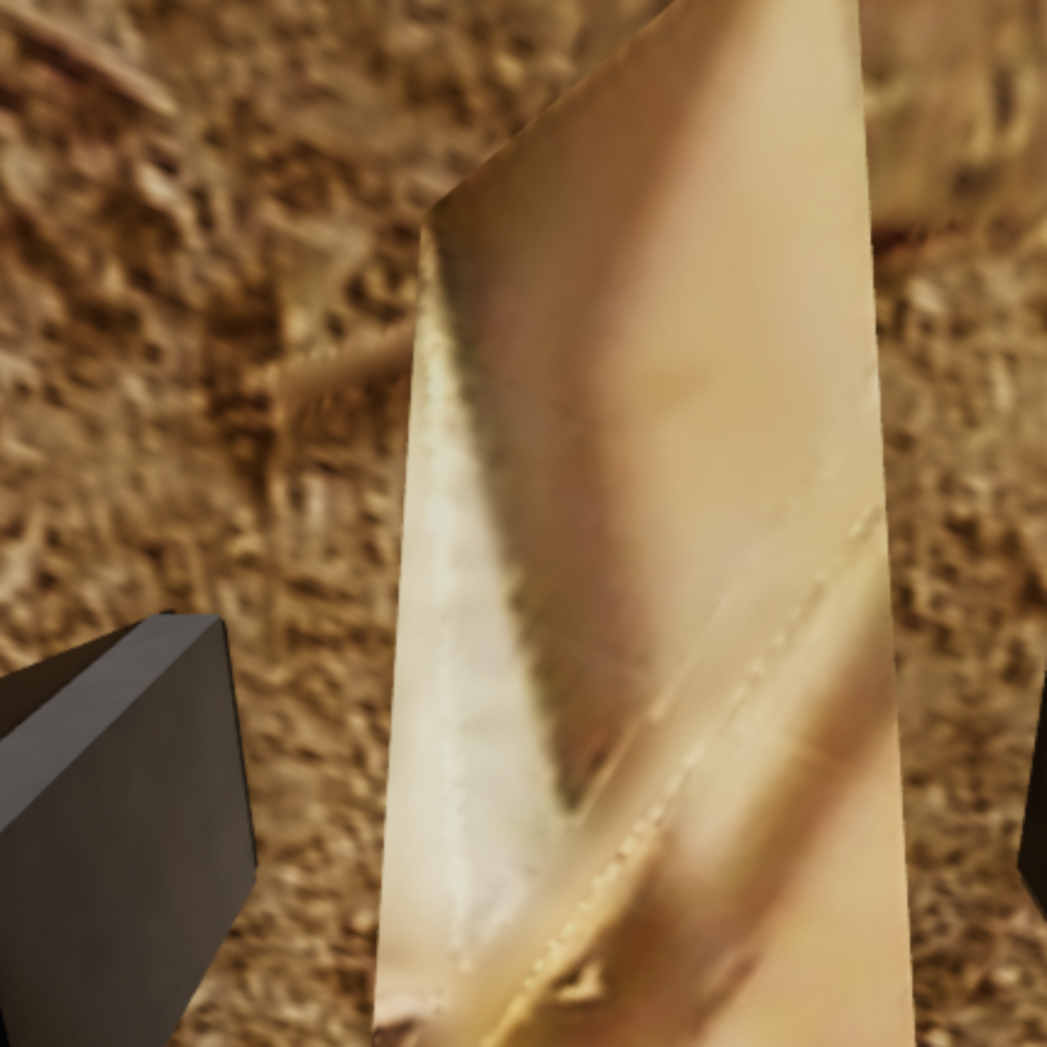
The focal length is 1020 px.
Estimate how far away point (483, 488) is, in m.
0.096
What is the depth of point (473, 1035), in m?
0.117
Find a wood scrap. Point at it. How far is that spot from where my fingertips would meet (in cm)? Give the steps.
Where the fingertips would meet: pixel (638, 711), depth ≈ 10.0 cm
Wood scrap: pixel (659, 979), depth ≈ 11.4 cm
Forward = object depth - fingertip depth = 11.4 - 10.0 = 1.4 cm
Right of the fingertips ≈ 0.3 cm
Down from the fingertips ≈ 3.2 cm
Distance = √(forward² + right² + down²) = √(1.4² + 0.3² + 3.2²) = 3.5 cm
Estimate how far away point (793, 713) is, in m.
0.104
